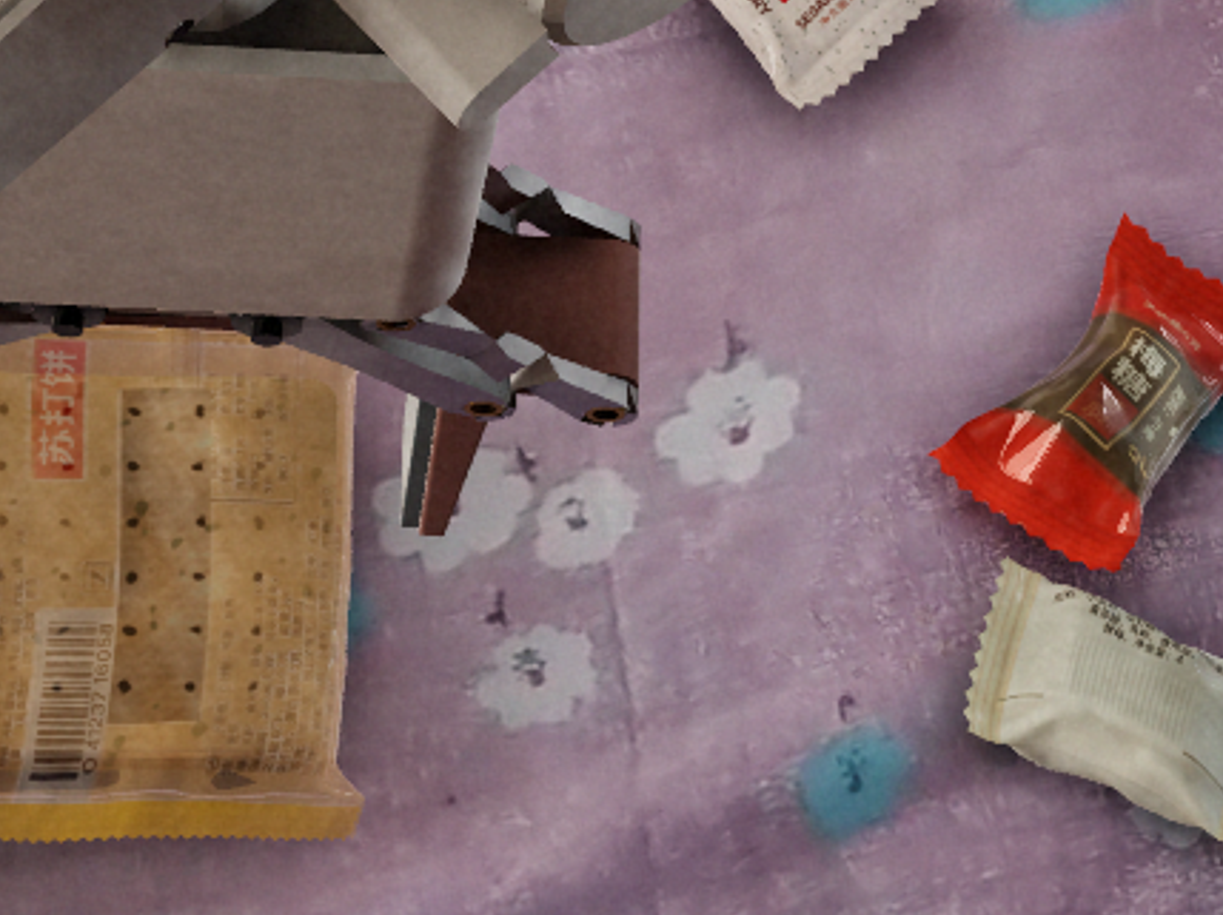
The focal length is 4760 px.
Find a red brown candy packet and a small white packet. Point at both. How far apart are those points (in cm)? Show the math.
Red brown candy packet: pixel (1033, 451), depth ~ 83.2 cm
Small white packet: pixel (1113, 682), depth ~ 81.6 cm
Difference in the image plane ~ 4.1 cm
Depth difference = 83.2 - 81.6 = 1.6 cm
Straight-line distance = sqrt(difference in the image plane**2 + depth difference**2) = sqrt(4.1**2 + 1.6**2) = 4.4 cm
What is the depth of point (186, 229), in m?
0.641
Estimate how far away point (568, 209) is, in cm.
71.3
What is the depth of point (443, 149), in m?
0.617
